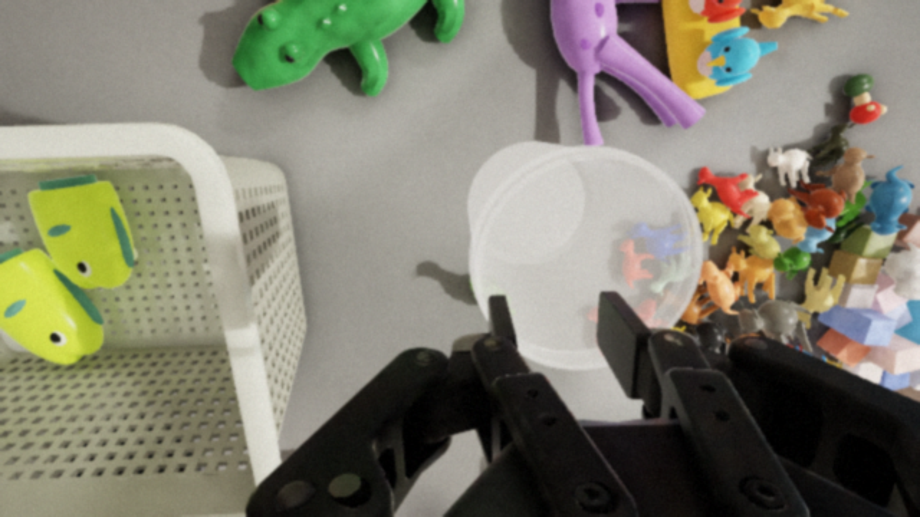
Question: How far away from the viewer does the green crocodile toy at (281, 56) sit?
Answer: About 0.25 meters

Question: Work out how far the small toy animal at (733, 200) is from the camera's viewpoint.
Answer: About 0.30 meters

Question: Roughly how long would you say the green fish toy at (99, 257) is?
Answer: About 0.07 meters

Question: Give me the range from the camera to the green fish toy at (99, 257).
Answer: About 0.27 meters

